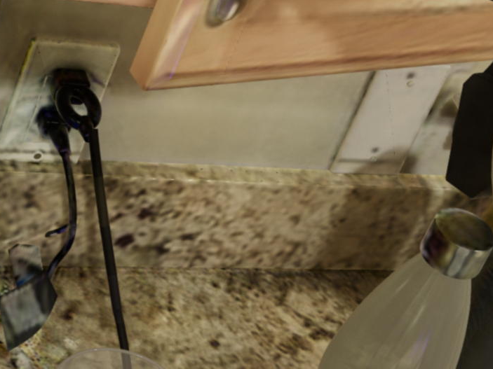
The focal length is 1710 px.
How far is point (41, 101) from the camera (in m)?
1.288
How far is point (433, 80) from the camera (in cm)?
143.0
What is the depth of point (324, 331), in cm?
144.6
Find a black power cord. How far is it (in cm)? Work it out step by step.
Pixel: (59, 127)
Edge pixels: (59, 153), (85, 70)
Span in pixels = sqrt((85 - 59)**2 + (153 - 70)**2) = 87 px
Physical span ~ 6.5 cm
Depth = focal length * physical span / span in pixels = 1710 * 6.5 / 87 = 127.8 cm
